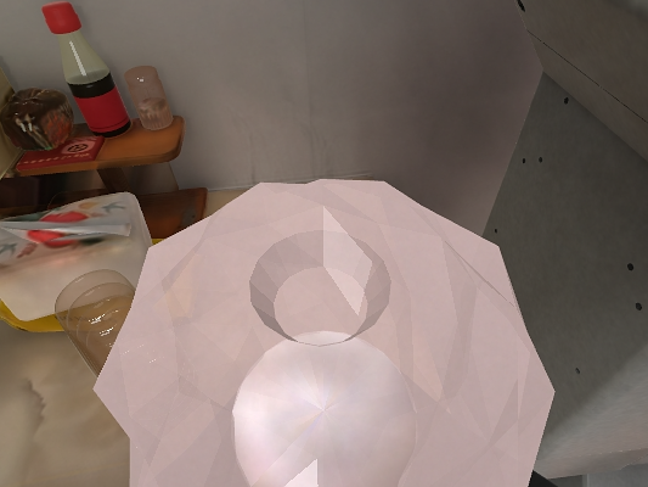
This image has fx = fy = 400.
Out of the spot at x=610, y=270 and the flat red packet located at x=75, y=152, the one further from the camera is the flat red packet located at x=75, y=152.
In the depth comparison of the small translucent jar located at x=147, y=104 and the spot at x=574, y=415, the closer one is the spot at x=574, y=415.
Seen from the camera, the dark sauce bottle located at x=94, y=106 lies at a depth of 487 mm.
